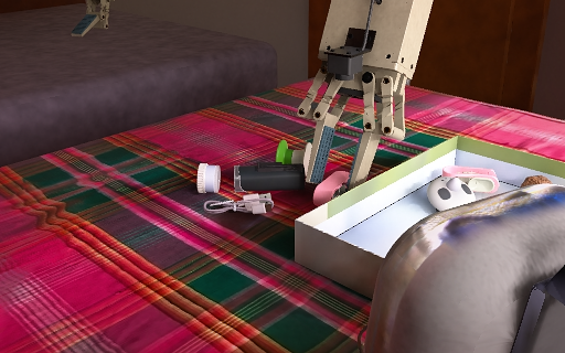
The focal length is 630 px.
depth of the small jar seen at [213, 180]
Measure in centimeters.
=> 59.2 cm.
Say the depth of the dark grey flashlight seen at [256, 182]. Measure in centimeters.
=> 59.9 cm or so.
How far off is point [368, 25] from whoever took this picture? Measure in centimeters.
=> Close to 54.5 cm.
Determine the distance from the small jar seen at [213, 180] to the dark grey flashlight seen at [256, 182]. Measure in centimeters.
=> Estimated: 4.1 cm.
